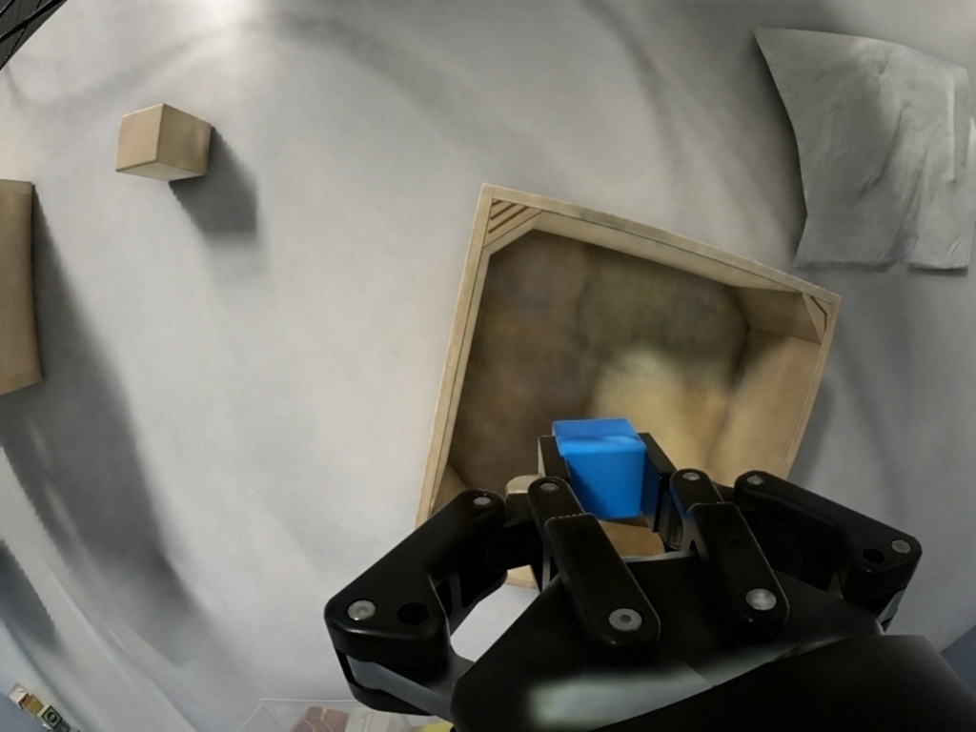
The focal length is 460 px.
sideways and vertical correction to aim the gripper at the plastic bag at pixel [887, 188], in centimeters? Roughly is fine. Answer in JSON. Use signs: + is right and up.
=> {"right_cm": 17, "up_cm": 13}
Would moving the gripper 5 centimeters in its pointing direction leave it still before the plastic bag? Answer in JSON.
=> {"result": false}
